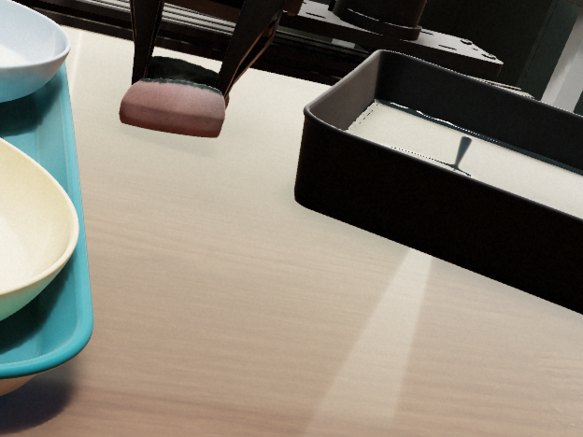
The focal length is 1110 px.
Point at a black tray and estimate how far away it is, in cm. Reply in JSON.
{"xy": [446, 150], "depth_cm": 68.1}
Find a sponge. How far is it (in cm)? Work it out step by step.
Position in the image: (192, 91)
Edge pixels: (130, 86), (226, 107)
Apparent span = √((226 − 130)² + (107 − 86)²) = 98 px
True span ≈ 5.0 cm
Depth = focal length × true span ÷ apparent span = 1110 × 5.0 ÷ 98 = 56.6 cm
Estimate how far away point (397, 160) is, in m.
0.51
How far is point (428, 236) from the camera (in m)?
0.52
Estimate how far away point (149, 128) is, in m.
0.57
